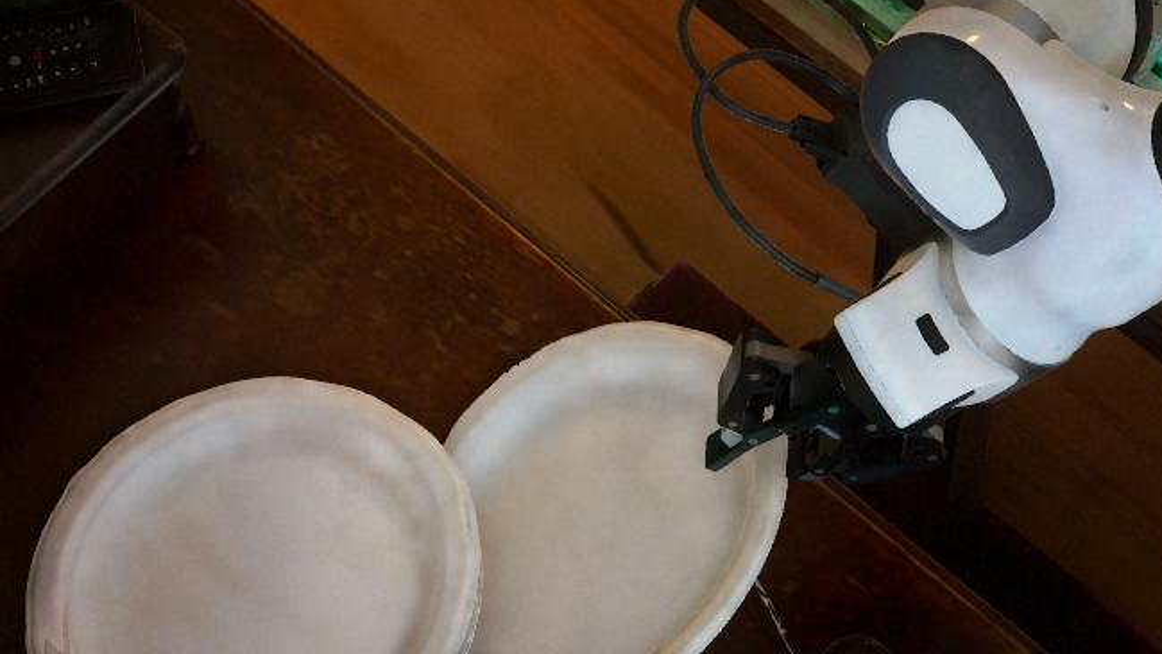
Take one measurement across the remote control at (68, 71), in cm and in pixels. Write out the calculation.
Physical span ≈ 5.2 cm
Endpoints: (58, 16), (75, 102)
Span in pixels = √((75 - 58)² + (102 - 16)²) = 88 px
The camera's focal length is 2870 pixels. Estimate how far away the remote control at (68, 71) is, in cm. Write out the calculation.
Depth = focal length · physical span / span in pixels = 2870 · 5.2 / 88 = 169.6 cm
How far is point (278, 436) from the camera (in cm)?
167.0
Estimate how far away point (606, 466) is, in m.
1.637
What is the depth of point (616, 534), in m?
1.607
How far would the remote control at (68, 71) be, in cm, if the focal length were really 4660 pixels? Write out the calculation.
Depth = focal length · physical span / span in pixels = 4660 · 5.2 / 88 = 275.4 cm
